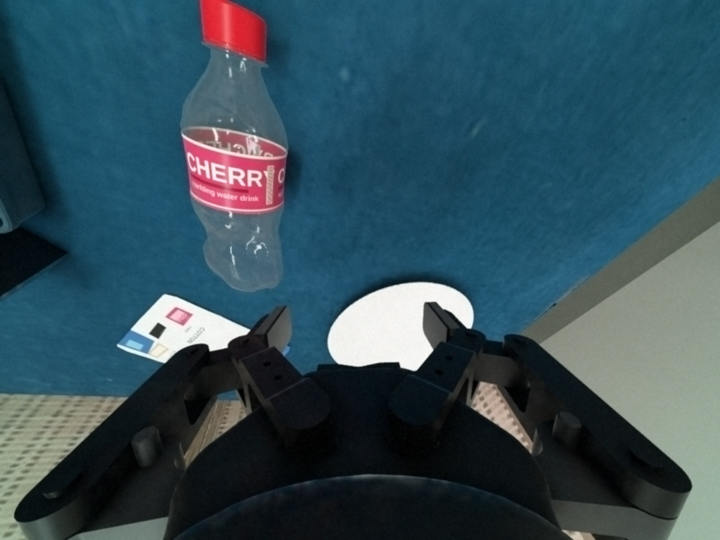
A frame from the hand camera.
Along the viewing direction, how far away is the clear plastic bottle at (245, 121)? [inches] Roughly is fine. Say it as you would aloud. five inches
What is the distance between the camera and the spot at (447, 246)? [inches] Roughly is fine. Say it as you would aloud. ten inches
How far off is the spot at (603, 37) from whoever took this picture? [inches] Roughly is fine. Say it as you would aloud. six inches
